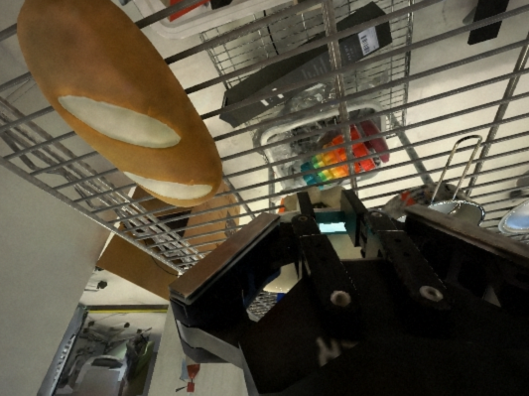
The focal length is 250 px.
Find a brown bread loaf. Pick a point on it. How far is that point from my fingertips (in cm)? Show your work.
Where the fingertips would meet: at (324, 204), depth ≈ 17.1 cm
Brown bread loaf: at (115, 78), depth ≈ 10.9 cm
Forward = object depth - fingertip depth = 10.9 - 17.1 = -6.2 cm
Right of the fingertips ≈ -10.2 cm
Down from the fingertips ≈ -5.7 cm
Total distance = √(forward² + right² + down²) = √((-6.2)² + (-10.2)² + (-5.7)²) = 13.2 cm
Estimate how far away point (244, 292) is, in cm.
10.7
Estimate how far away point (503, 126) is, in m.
1.06
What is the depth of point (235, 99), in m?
0.69
